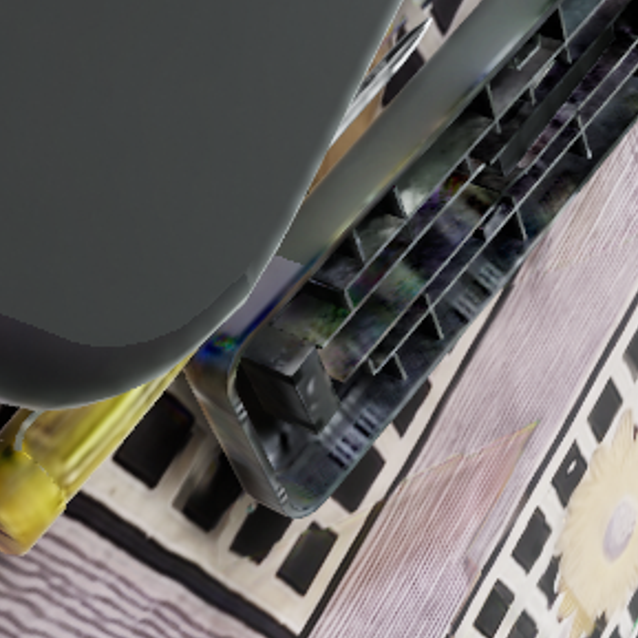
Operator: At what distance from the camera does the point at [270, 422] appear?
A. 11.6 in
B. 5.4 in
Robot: A
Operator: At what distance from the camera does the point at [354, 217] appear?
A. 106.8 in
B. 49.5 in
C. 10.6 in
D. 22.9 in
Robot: C
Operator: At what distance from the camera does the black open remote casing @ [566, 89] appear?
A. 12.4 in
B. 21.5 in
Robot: A
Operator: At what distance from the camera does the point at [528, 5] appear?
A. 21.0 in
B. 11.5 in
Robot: B
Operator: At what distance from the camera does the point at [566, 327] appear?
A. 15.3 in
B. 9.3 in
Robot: A
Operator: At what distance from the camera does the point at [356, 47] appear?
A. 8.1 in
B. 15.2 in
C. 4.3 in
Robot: A
